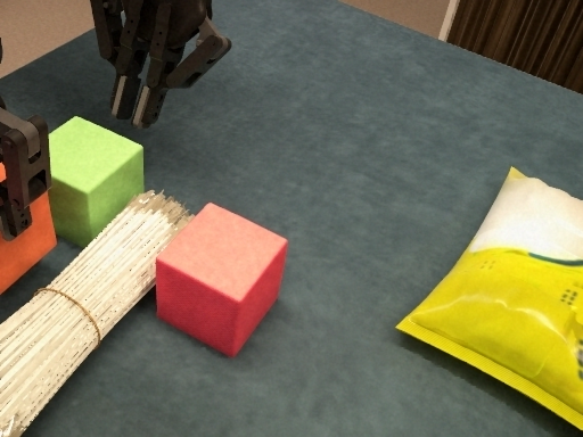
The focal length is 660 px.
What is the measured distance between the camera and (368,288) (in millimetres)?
556

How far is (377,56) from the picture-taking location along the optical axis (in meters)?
0.828

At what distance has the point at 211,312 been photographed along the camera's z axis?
0.465m

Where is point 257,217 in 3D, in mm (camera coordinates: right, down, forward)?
(-30, -1, 599)

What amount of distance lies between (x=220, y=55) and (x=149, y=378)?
0.263 meters

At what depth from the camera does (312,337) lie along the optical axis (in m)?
0.514

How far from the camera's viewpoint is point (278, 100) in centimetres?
73.3

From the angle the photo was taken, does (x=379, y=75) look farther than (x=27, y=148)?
Yes

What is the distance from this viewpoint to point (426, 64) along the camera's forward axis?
0.829 m

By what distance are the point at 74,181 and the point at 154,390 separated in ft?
0.552

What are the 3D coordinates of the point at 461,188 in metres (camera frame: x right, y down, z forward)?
(0.171, -0.030, 0.665)

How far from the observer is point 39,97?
0.682 m

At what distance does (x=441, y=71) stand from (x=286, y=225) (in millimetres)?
352

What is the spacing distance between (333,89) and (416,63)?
0.442 feet

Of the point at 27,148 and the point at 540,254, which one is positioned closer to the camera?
the point at 27,148

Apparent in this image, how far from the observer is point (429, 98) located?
775mm

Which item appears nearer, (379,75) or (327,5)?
(379,75)
